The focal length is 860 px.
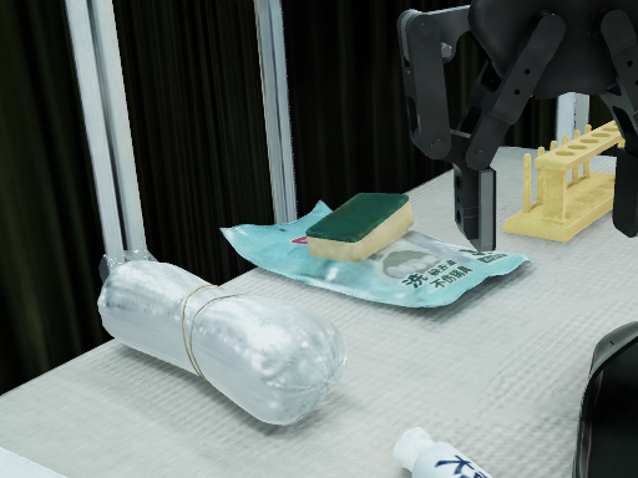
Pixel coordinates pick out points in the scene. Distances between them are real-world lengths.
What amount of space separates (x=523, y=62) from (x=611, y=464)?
0.280m

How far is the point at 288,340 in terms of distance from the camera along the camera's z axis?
21.88 inches

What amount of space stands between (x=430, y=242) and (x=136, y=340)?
1.056 feet

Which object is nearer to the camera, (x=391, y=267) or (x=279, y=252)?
(x=391, y=267)

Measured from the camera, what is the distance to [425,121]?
351 mm

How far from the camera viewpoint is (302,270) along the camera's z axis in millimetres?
837

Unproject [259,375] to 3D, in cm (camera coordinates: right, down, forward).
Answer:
(-3.8, 8.8, 55.6)

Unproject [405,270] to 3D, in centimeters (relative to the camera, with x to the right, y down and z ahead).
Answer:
(7.9, 2.9, 78.8)

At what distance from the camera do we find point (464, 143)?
362mm

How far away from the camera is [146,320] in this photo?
2.147ft

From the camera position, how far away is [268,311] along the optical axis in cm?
57.6

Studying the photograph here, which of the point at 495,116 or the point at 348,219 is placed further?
the point at 348,219

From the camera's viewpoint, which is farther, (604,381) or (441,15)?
(604,381)

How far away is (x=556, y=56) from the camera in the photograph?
1.149 ft

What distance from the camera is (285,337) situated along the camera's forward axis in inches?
21.91

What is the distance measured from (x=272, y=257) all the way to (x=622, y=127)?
527 millimetres

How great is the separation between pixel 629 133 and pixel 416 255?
1.450 ft

